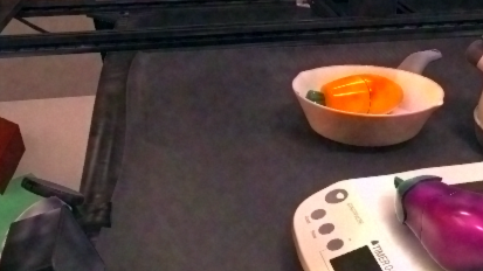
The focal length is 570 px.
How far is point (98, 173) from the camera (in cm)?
41.2
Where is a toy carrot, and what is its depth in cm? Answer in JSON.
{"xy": [379, 88], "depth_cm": 45.9}
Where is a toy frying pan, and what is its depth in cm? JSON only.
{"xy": [322, 118], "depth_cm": 42.3}
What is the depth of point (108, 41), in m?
0.645
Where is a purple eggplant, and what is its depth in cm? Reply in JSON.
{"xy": [432, 213], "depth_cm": 25.8}
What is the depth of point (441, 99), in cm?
42.8
